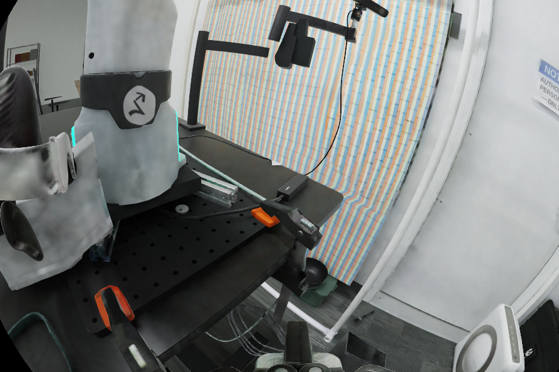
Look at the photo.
To be in line with the black hub near [299, 179], the fingertips should slide 9 mm right.
Aligning the fingers with the black hub near [299, 179], as seen in the wrist camera, takes a vertical move of 102 mm up.
To reach the point at [121, 268], the hand has to go left.
